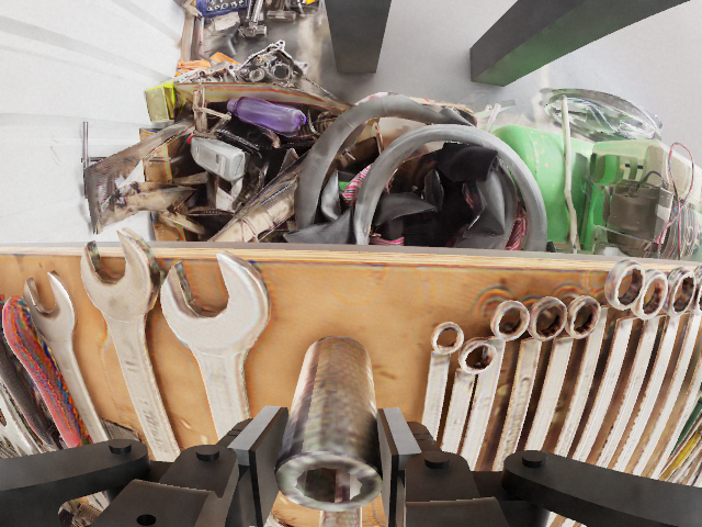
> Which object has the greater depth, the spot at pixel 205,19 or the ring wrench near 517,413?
The spot at pixel 205,19
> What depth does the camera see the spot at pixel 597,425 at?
Approx. 13.6 centimetres
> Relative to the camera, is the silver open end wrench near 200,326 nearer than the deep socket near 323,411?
Nope
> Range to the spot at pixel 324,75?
Approx. 105.1 centimetres
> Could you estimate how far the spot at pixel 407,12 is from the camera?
Approx. 97.3 centimetres
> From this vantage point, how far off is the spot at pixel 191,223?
Approx. 98.3 centimetres
